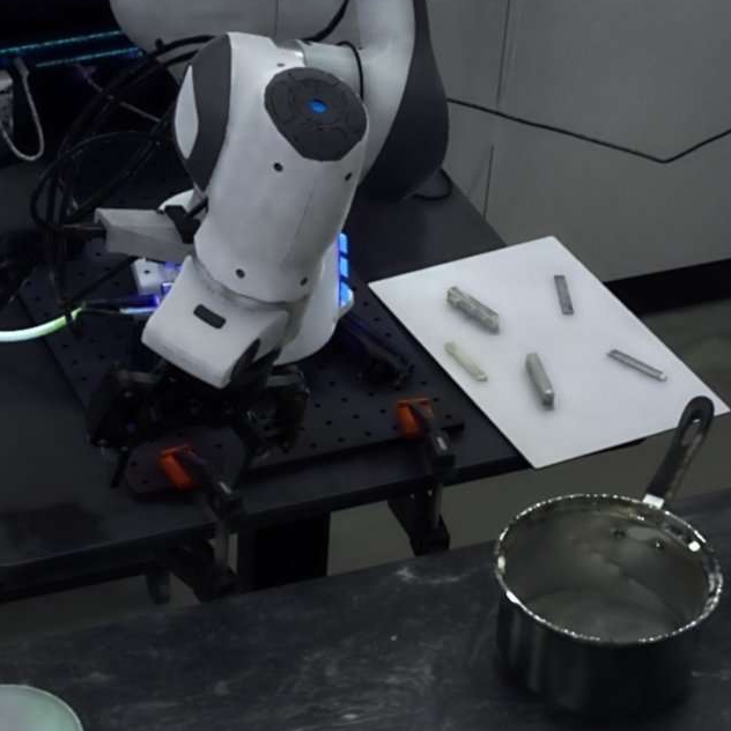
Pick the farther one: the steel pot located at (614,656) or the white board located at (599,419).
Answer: The white board.
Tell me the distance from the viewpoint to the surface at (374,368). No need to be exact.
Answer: 8 ft.
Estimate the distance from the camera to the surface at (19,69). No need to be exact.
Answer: 9 ft.
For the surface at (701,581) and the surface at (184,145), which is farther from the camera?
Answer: The surface at (701,581).
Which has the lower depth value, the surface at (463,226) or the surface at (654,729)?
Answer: The surface at (654,729).
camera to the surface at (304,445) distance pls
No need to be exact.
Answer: 8 ft.
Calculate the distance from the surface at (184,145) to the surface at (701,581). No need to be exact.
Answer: 2 ft.
